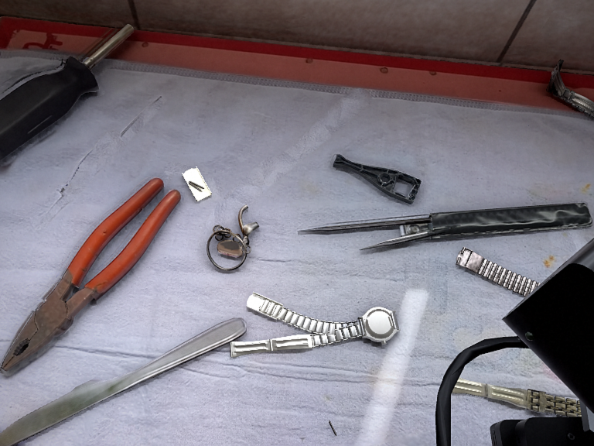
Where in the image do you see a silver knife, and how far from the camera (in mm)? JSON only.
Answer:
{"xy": [184, 353], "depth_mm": 418}

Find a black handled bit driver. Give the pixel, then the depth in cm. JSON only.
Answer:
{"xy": [44, 104], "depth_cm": 47.0}

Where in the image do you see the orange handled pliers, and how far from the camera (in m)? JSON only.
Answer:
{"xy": [44, 326], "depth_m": 0.413}

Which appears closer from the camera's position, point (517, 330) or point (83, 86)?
point (517, 330)

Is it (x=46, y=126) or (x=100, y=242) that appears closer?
(x=100, y=242)

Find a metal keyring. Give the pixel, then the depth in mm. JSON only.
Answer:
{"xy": [233, 245], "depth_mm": 452}

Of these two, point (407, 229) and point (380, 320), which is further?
point (407, 229)

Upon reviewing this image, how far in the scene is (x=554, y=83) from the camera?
52.1cm

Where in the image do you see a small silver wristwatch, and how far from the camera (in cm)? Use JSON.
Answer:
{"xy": [372, 323], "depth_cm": 43.0}

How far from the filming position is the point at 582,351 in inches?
7.64

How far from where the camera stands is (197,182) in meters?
0.476

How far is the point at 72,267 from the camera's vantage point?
431mm

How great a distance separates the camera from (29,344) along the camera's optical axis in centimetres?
40.8

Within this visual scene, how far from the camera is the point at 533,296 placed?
20.1cm

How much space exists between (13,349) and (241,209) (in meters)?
0.198

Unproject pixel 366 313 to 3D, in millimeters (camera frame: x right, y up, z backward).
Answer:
(54, -70, -435)

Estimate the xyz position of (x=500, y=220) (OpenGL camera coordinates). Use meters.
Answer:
(0.168, 0.002, -0.467)

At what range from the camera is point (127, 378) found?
409 millimetres

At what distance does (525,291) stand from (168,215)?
11.62 inches

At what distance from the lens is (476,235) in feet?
1.539

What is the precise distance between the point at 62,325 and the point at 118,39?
261 millimetres

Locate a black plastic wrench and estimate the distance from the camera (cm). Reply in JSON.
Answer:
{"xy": [387, 187], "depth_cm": 48.1}
